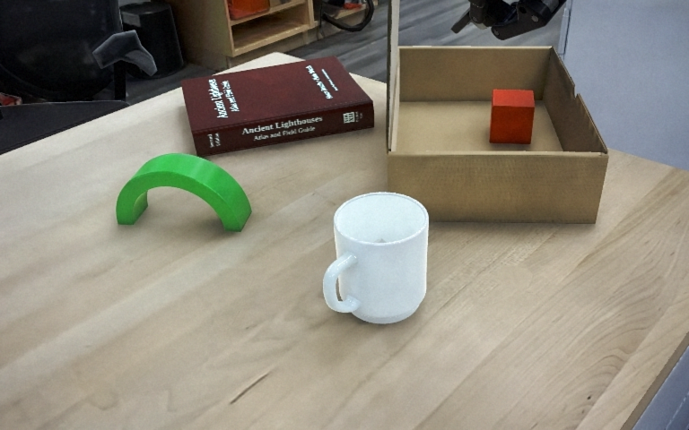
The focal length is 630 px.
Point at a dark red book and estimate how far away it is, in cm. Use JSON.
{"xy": [218, 112], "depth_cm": 85.0}
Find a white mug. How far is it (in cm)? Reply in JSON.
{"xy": [387, 297], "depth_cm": 52.2}
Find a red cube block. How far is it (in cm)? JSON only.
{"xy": [511, 126], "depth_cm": 78.7}
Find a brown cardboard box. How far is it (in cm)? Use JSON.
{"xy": [423, 90], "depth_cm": 91.8}
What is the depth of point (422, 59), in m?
0.894
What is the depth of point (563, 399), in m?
0.469
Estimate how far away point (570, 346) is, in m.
0.513
